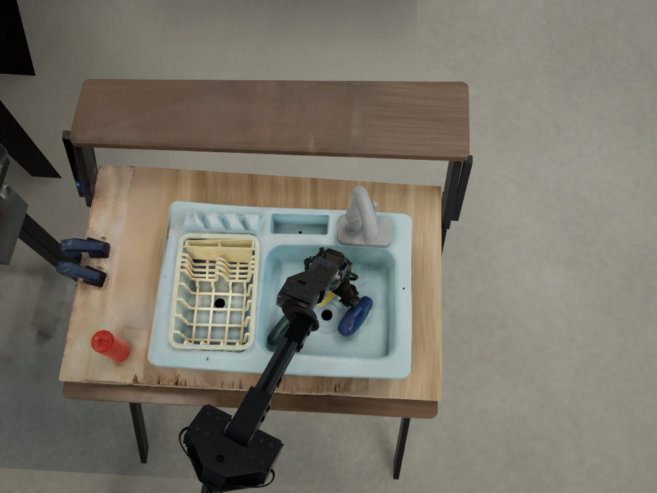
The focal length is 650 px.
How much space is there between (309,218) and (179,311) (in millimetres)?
255

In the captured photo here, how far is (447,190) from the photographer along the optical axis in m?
1.15

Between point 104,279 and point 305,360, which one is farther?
point 104,279

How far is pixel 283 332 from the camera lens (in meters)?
1.02

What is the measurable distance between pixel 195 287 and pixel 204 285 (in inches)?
0.58

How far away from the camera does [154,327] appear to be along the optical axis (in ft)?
3.24

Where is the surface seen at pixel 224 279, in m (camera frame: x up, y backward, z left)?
(-0.054, -1.070, 0.170)

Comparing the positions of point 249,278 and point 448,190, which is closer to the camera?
point 249,278

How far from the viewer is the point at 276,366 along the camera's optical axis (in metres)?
0.79

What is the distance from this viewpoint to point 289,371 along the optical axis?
97.1cm

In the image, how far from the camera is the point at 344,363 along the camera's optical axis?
977 millimetres

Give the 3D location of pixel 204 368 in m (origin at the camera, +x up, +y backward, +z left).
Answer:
(-0.181, -0.970, 0.184)

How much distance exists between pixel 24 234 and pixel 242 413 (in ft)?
3.20

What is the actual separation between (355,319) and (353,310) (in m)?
0.01

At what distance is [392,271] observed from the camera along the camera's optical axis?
1046mm

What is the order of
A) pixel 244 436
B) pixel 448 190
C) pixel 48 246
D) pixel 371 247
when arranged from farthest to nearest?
pixel 48 246 → pixel 448 190 → pixel 371 247 → pixel 244 436

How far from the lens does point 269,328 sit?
1.04m

